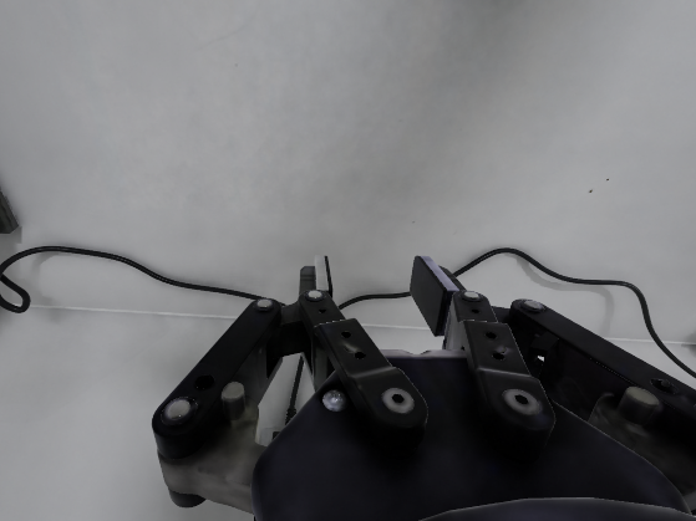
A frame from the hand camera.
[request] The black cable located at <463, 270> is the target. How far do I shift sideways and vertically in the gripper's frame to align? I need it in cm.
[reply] You'd move 18.1 cm to the right and 12.1 cm down.
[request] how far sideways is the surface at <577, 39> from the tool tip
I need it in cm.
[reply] I'd say 21.0 cm to the right.
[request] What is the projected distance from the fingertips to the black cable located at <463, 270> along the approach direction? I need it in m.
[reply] 0.249 m or so.
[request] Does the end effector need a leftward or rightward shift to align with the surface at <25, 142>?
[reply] The surface at <25, 142>? left.
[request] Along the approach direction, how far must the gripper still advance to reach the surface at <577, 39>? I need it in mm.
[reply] Roughly 199 mm.
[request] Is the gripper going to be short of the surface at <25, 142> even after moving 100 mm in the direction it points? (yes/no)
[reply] Yes
